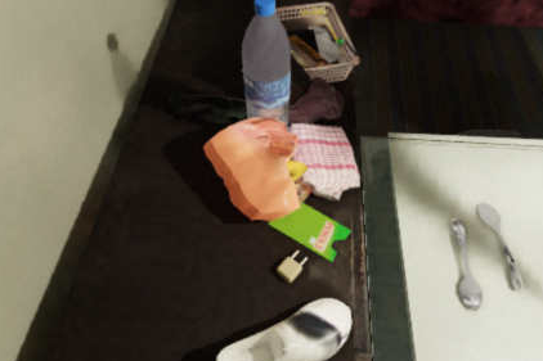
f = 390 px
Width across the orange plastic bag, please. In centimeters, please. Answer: 13.8
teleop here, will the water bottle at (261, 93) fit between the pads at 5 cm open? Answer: no
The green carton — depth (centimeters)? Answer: 68.8
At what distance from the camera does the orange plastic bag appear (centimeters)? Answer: 66.4
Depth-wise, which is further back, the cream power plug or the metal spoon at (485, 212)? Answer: metal spoon
